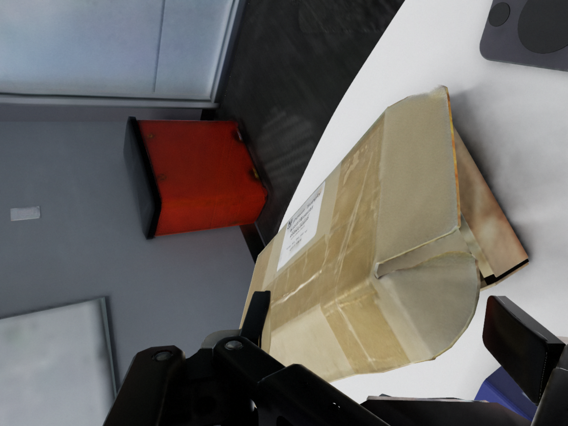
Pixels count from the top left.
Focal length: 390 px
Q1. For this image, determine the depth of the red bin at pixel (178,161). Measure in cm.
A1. About 203.7 cm.

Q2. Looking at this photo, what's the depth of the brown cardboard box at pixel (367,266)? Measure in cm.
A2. About 18.8 cm.

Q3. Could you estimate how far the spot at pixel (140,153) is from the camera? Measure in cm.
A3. About 197.1 cm.

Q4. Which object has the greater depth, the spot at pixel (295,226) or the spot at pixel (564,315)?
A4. The spot at pixel (295,226).

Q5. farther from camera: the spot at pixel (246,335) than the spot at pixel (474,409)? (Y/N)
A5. Y.

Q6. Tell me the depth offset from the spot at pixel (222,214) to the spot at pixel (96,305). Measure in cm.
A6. About -36.0 cm.

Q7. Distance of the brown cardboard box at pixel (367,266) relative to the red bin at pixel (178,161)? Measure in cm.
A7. About 196.2 cm.

